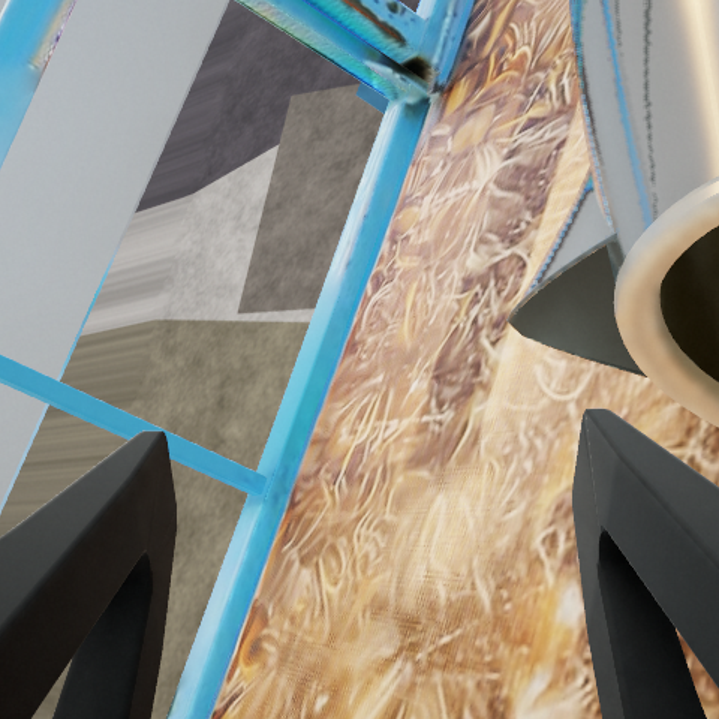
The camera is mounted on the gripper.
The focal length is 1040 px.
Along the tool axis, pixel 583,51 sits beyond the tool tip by 0.071m.
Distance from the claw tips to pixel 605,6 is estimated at 0.080m.
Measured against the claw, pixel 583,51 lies right.
